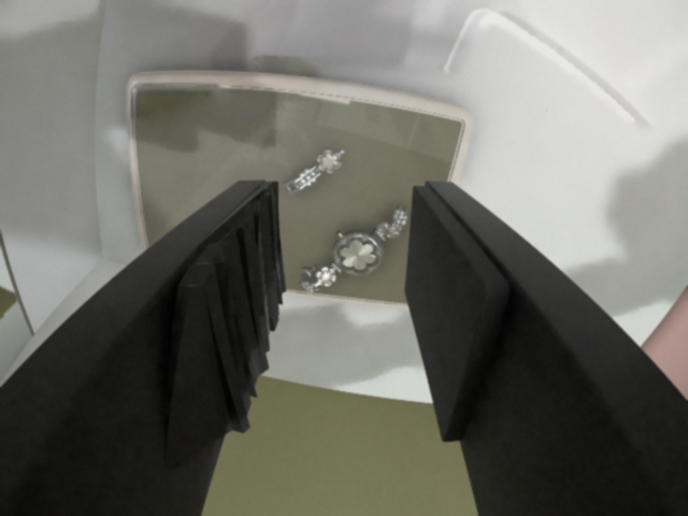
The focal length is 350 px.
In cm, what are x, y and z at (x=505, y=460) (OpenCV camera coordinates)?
(1.7, 2.2, 3.1)

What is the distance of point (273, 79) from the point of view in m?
0.153

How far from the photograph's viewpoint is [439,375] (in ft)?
0.166

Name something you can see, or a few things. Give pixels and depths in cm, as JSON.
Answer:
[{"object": "small silver bracelet link", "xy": [329, 166], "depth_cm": 17.3}, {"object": "silver watch", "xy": [355, 246], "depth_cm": 19.4}]

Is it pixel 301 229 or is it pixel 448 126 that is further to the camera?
pixel 301 229

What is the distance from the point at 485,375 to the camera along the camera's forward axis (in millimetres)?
39

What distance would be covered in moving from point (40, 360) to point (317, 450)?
1.261 metres

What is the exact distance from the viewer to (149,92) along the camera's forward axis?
0.500 ft

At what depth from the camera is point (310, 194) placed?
0.608 ft

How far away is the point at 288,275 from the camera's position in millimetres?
215

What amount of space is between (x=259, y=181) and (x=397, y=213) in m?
0.118

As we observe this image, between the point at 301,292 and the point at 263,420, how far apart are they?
1098mm

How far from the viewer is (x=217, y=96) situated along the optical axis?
15.6 centimetres

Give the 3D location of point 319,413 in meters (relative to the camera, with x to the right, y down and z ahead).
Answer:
(-0.090, 0.579, 1.227)

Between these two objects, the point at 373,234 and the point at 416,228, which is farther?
the point at 373,234

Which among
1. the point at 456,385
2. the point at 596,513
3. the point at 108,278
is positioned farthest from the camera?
the point at 108,278

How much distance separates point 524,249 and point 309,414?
131.4 cm

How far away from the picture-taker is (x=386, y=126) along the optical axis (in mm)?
165
